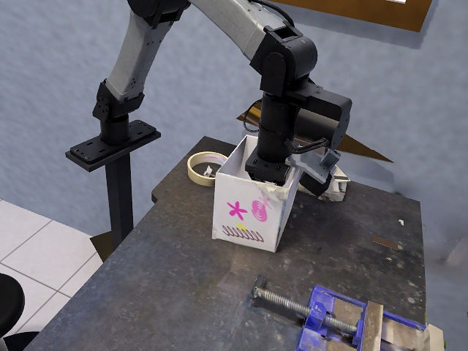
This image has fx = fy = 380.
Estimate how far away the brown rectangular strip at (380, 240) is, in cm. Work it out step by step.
Real size ≈ 4.7 cm
Endpoints: (372, 238), (397, 246)
Apparent size = √((397 − 372)² + (246 − 238)²) = 26 px
Depth = focal length × real size ÷ apparent size = 380 × 4.7 ÷ 26 = 68.7 cm
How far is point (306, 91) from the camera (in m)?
0.53
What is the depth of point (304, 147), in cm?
52.1
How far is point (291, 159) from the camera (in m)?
0.60
